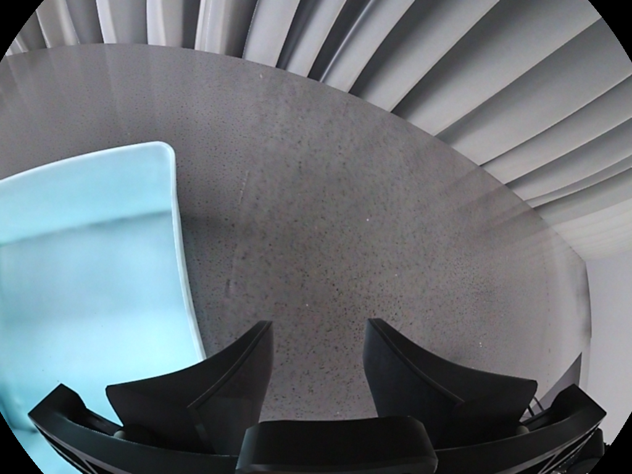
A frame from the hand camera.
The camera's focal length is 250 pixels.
You're trying to reach the spot at pixel (129, 157). Move left or right? Reply in plain English.
Answer: My answer: left.
How far left/right must the TCP travel to sit in line with the spot at pixel (323, 14)? Answer in centimeters. Reply in plain English.
Answer: Something like 0.8 centimeters to the right.
Work out how much the end effector should move sideways and vertically to point at the spot at pixel (310, 108). Answer in centimeters. Reply in plain English.
Answer: That's 1.0 centimeters to the left and 19.2 centimeters up.
How far ahead of the fingertips, in the direction they point, is the spot at pixel (310, 108)? Answer in centimeters. Reply in plain English.
Answer: The spot at pixel (310, 108): 27.7 centimeters.
